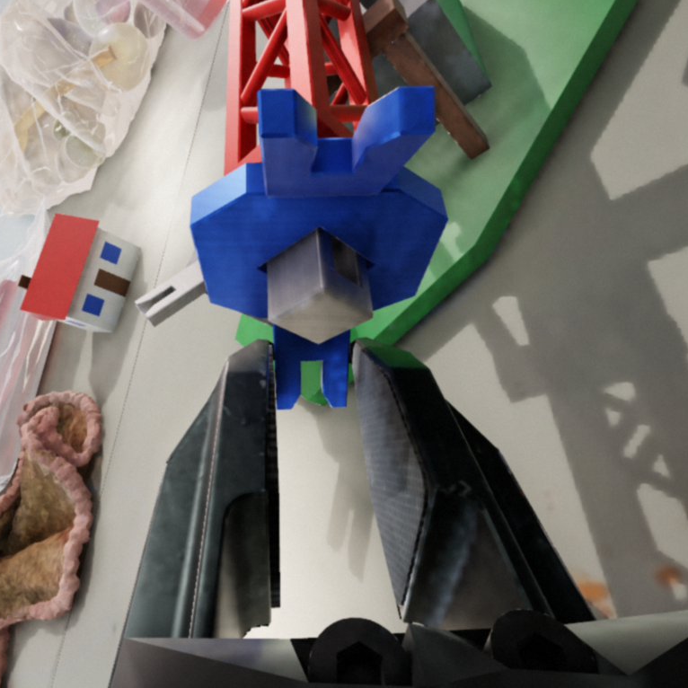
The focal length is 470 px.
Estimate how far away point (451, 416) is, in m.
0.065
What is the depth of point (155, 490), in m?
0.229
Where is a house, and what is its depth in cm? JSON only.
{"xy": [75, 259], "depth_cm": 31.0}
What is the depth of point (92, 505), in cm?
27.2
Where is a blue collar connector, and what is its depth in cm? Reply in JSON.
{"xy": [369, 179], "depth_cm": 5.4}
